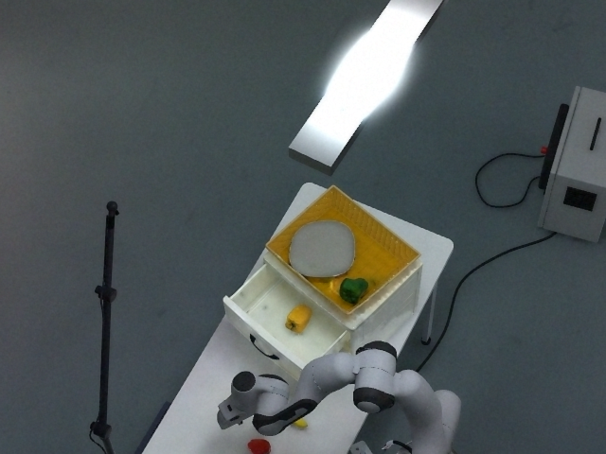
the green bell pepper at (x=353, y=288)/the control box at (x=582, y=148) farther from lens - The control box.
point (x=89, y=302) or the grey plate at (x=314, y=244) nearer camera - The grey plate at (x=314, y=244).
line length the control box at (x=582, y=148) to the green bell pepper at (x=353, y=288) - 157 cm.
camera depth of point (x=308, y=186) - 506 cm.
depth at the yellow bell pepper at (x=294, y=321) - 451 cm.
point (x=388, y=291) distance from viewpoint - 444 cm.
